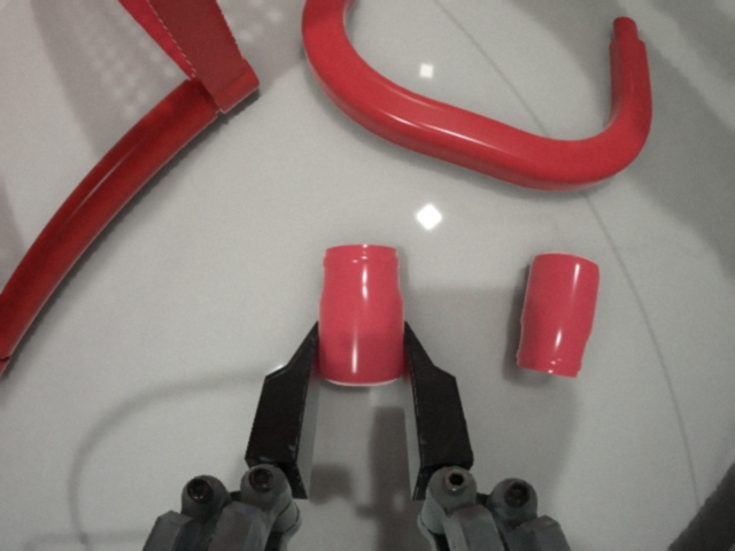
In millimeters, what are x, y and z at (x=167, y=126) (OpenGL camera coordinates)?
(-80, 59, -125)

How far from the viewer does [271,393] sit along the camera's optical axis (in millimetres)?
88

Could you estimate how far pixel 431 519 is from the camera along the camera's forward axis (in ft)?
0.220

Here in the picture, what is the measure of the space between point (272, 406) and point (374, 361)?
3.3 centimetres

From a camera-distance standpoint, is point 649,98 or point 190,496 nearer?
point 190,496

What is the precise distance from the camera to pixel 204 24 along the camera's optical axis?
9.4 centimetres

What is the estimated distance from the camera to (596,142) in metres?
0.125

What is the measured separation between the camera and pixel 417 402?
0.086 metres

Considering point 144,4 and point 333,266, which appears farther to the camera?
point 144,4

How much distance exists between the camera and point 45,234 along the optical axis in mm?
118

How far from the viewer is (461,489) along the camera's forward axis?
62 millimetres

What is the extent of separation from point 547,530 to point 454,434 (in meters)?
0.032

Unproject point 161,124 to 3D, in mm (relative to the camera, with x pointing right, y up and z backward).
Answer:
(-82, 60, -123)

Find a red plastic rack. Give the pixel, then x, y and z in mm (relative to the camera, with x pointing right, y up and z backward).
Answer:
[185, 37], at (-59, 77, -92)

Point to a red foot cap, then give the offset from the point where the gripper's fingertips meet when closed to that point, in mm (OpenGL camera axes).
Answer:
[356,320], offset (-1, 4, 22)

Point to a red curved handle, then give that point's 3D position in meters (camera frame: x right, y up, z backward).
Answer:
(436, 127), at (0.025, 0.053, -0.125)

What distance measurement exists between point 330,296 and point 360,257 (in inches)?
0.58

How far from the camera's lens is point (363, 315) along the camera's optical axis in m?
0.105

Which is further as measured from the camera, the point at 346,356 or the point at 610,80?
the point at 610,80

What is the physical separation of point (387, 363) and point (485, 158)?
0.081 m
